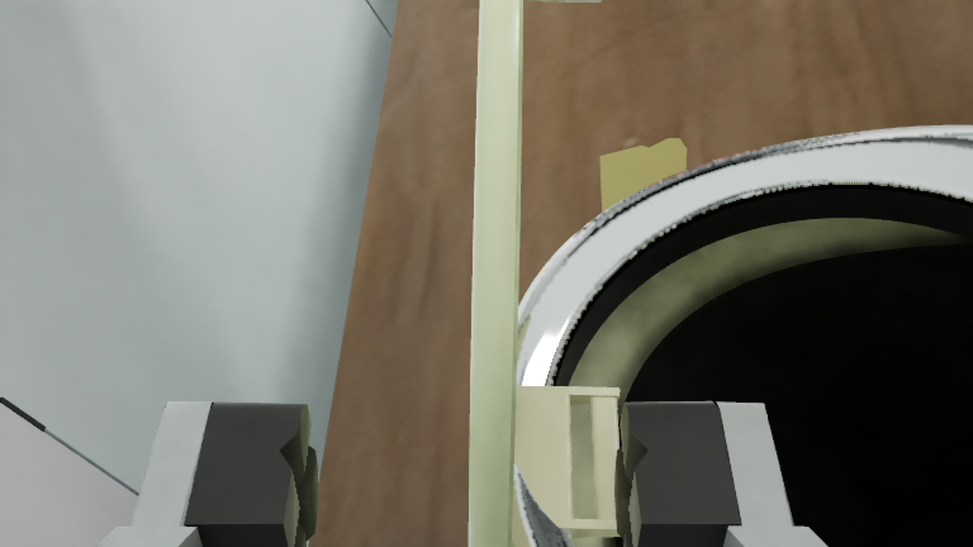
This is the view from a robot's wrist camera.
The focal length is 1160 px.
> Looking down the gripper's axis, how far ahead of the tips is the point at (20, 27)?
29.6 cm
> gripper has to go right for the point at (916, 165)? (Y/N)
Y
> Compared with the jaws, is the point at (341, 432) on the left or the right?
left
> How far do I shift left or right to line up with the point at (20, 27)?
17.1 cm left
> Please report the distance between the lens and the point at (341, 432).
43.6 cm
